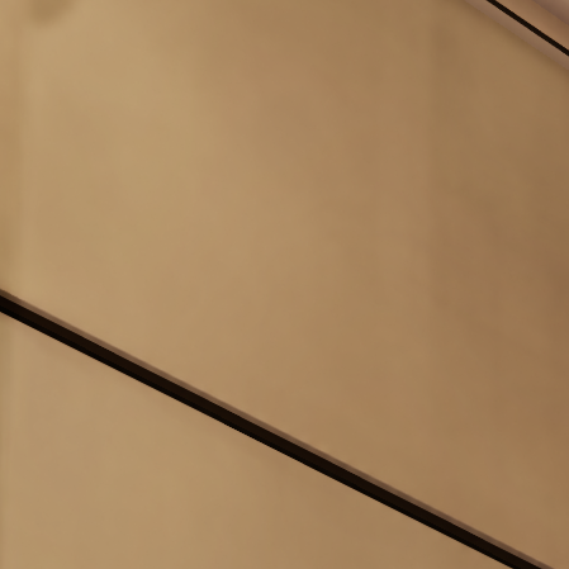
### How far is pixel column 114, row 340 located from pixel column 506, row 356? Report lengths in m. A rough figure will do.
Approximately 0.3 m

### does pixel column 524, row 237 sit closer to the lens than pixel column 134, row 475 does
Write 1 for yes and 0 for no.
0

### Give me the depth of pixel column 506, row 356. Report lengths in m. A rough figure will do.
Approximately 1.8 m

